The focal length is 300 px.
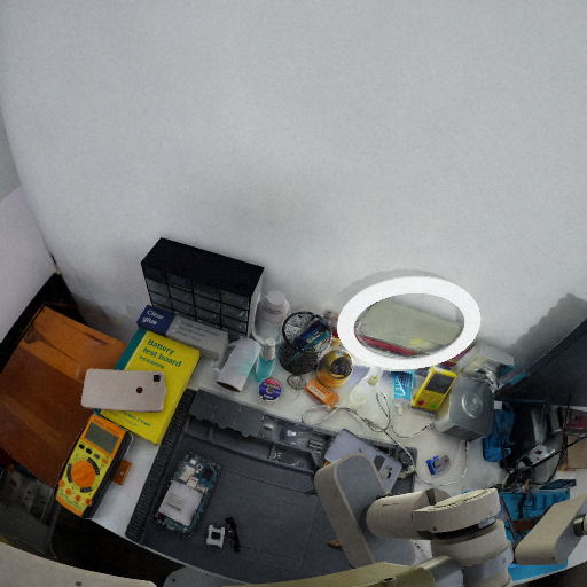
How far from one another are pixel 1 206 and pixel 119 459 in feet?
2.199

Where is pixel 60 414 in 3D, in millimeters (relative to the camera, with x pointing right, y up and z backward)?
(-549, -285, -528)

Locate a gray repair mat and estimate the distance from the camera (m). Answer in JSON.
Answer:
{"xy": [265, 510], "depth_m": 0.411}

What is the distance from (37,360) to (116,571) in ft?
3.017

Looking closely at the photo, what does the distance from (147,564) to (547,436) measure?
143.5 centimetres

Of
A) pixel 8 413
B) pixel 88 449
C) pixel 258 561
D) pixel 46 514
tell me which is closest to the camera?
pixel 258 561

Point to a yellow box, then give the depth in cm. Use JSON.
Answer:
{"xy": [174, 360], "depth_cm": 53.3}

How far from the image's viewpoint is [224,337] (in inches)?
22.48

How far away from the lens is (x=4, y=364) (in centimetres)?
58.3

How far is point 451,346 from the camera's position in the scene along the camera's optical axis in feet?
1.800

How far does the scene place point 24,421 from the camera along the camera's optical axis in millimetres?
483

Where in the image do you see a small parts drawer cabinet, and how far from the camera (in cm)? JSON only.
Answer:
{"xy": [193, 274], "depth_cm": 51.3}

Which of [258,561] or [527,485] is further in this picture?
[527,485]

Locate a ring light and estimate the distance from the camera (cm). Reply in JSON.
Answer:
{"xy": [472, 311], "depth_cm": 45.6}

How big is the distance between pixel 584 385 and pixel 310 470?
0.698 meters

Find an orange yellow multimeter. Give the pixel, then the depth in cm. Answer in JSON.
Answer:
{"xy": [86, 475], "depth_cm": 34.7}

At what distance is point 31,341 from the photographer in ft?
2.020

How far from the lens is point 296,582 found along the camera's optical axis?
11.0 cm

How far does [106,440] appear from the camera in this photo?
39.7cm

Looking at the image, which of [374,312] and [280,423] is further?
[374,312]

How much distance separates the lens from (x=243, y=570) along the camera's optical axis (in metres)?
0.334

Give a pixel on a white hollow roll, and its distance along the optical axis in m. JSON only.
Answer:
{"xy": [244, 353], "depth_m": 0.570}

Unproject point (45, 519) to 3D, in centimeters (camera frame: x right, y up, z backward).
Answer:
(-91.3, -83.3, -62.1)
